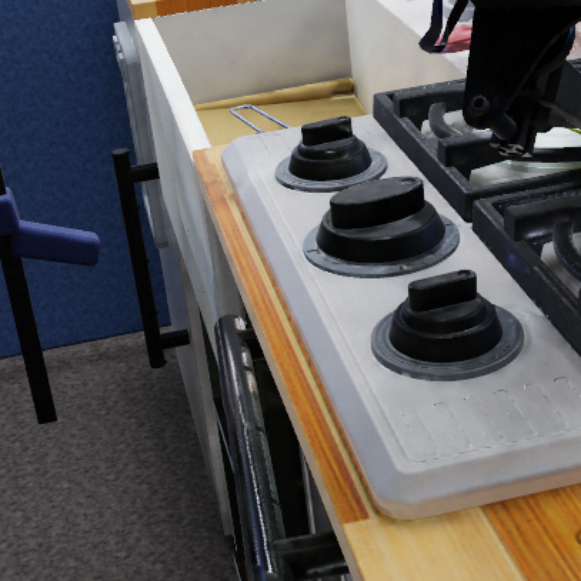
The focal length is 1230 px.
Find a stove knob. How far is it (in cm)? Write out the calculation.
Location: (440, 311)
Edge pixels: (388, 332), (493, 307)
Size in the image = √((493 - 388)² + (332 - 307)²) = 108 px
Physical size ≈ 3.4 cm
Distance from the camera = focal length · physical size / size in the image = 1230 · 3.4 / 108 = 38.7 cm
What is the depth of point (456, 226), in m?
0.469
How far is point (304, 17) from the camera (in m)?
0.930
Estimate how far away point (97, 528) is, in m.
1.201
